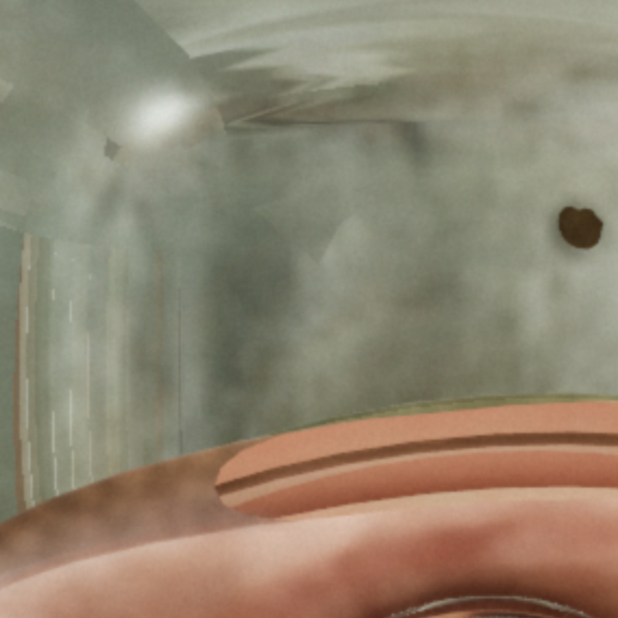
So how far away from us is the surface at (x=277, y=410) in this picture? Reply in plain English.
I'd estimate 0.108 meters.
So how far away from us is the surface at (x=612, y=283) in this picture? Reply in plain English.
I'd estimate 0.092 meters.
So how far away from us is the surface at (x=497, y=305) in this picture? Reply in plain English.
I'd estimate 0.098 meters.
